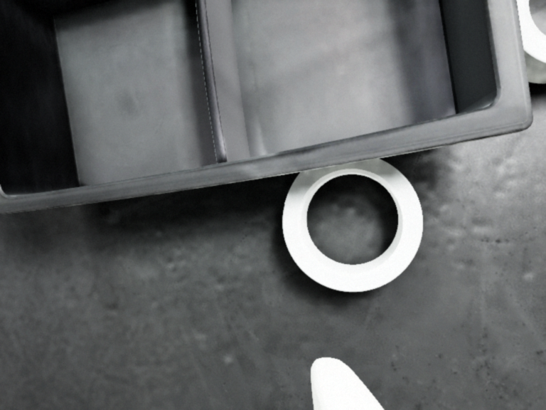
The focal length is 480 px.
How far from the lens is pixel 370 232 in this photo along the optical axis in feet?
0.596

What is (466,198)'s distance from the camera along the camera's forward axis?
0.175 metres

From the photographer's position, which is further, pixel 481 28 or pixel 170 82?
pixel 170 82

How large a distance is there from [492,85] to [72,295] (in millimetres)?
177

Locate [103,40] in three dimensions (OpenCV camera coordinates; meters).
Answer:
(-0.069, -0.067, 0.194)

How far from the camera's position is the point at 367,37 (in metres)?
0.176

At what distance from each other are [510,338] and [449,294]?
0.026 m

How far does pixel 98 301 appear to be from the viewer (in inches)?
7.96

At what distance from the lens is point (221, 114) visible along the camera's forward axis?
153 millimetres

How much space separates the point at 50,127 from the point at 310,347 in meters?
0.132

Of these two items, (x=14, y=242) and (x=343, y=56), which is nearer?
(x=343, y=56)

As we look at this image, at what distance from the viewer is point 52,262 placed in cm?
20.5

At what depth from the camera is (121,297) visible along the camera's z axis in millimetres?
200

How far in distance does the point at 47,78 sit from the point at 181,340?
0.117 m

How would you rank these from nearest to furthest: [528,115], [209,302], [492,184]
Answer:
1. [528,115]
2. [492,184]
3. [209,302]

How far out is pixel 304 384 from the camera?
0.617 feet

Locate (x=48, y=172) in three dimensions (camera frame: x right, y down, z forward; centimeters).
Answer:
(-8.4, -1.2, 18.1)
